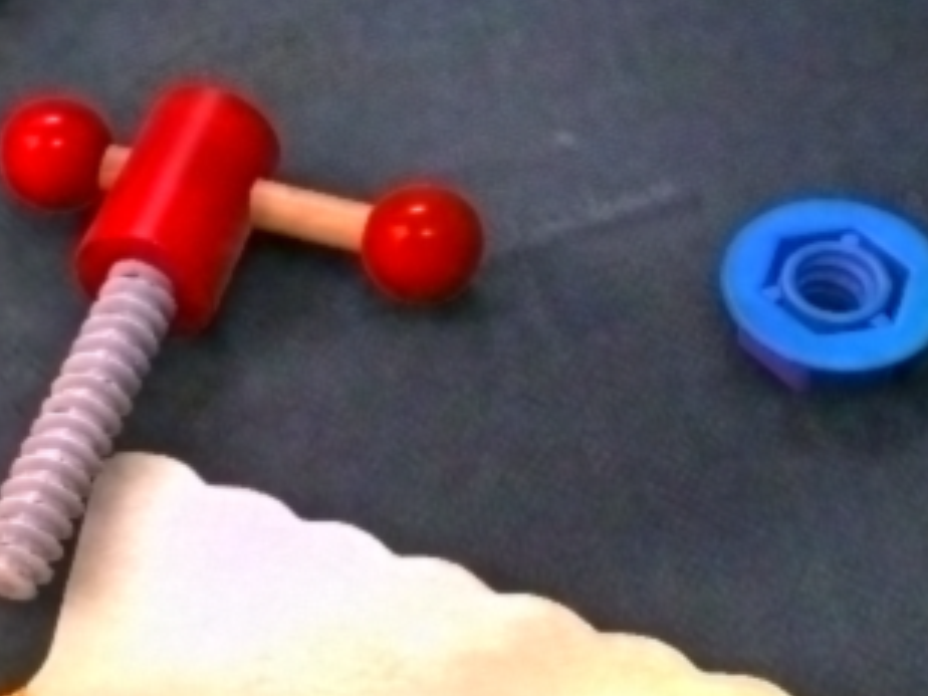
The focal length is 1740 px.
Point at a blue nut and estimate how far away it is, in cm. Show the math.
Position in the image: (905, 299)
Edge pixels: (762, 361), (903, 220)
Size in the image = √((903 - 762)² + (361 - 220)²) = 199 px
Physical size ≈ 3.1 cm
Distance from the camera = focal length · physical size / size in the image = 1740 · 3.1 / 199 = 27.1 cm
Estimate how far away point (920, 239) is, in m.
0.273
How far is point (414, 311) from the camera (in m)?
0.291
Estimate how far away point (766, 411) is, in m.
0.274
